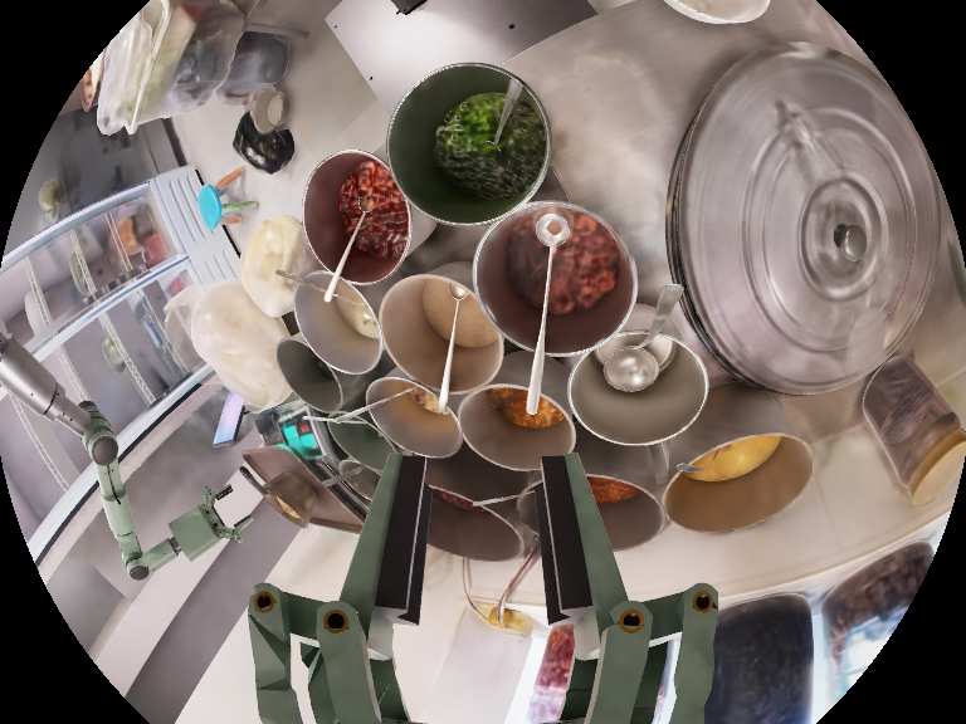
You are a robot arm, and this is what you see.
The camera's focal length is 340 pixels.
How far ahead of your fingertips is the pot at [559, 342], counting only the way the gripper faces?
192 millimeters.

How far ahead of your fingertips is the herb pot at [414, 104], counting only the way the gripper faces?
231 millimeters.

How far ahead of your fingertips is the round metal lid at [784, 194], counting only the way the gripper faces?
171 millimeters.

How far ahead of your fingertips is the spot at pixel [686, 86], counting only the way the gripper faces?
235 millimeters.

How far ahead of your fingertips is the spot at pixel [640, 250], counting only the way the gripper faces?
246 millimeters.

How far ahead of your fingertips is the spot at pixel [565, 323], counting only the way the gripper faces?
221 millimeters.

